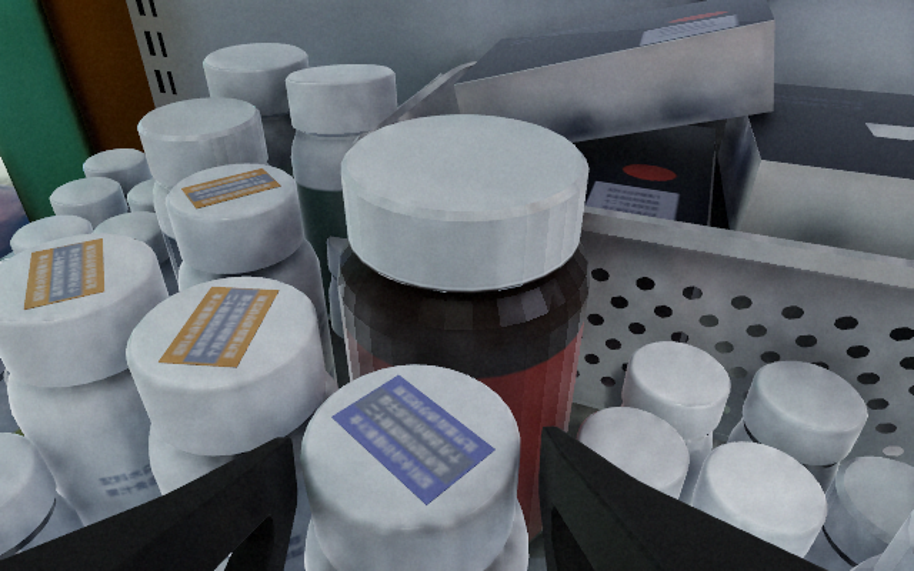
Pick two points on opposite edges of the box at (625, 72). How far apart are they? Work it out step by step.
Physical span ≈ 10.6 cm
Opposite edges: (457, 99), (773, 50)
Span in the image = √((773 - 457)² + (99 - 50)²) = 320 px
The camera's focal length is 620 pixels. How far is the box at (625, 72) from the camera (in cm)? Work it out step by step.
Distance from the camera = focal length × physical span / span in the image = 620 × 10.6 / 320 = 20.5 cm
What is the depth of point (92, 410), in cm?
14.7
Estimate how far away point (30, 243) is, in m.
0.244
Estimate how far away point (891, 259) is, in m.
0.161
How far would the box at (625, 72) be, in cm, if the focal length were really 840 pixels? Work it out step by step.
Distance from the camera = focal length × physical span / span in the image = 840 × 10.6 / 320 = 27.8 cm
